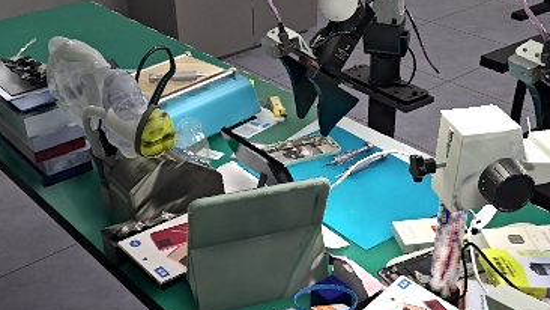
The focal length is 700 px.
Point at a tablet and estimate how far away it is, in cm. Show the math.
Position in the image: (286, 253)
Edges: (186, 260), (322, 235)
Size in the image = √((322 - 186)² + (260 - 235)²) = 138 px
Actual size ≈ 17.8 cm
Distance from the camera = focal length × actual size / size in the image = 700 × 17.8 / 138 = 90.3 cm
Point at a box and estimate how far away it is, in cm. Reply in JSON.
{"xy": [69, 131], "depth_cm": 114.1}
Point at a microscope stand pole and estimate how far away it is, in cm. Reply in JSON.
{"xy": [450, 246], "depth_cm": 80.0}
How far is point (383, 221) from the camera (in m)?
1.052
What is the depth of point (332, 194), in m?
1.117
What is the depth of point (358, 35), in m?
1.095
